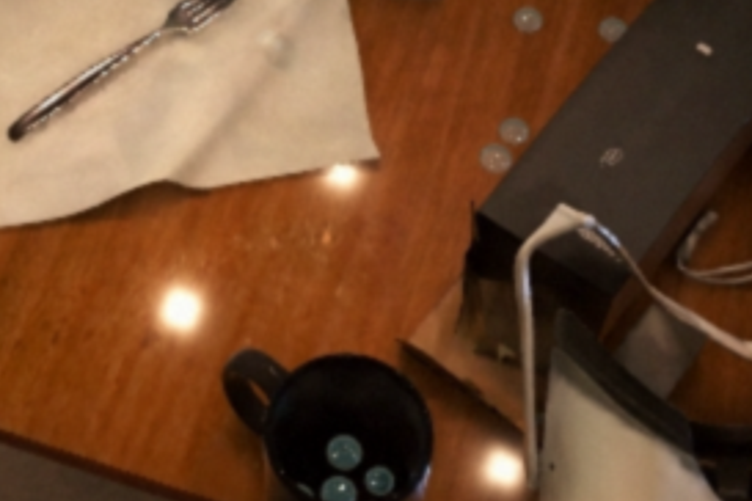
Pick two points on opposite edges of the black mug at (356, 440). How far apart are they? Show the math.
Physical size ≈ 8.5 cm
Edges: (264, 474), (429, 415)
Size in the image = √((429 - 264)² + (474 - 415)²) = 175 px
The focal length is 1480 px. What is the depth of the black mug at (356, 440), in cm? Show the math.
Depth = focal length · physical size / size in the image = 1480 · 8.5 / 175 = 71.9 cm
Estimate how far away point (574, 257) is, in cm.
78.6
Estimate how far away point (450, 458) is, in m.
0.80
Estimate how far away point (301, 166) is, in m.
0.90
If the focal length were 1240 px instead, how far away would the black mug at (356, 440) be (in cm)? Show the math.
Depth = focal length · physical size / size in the image = 1240 · 8.5 / 175 = 60.2 cm
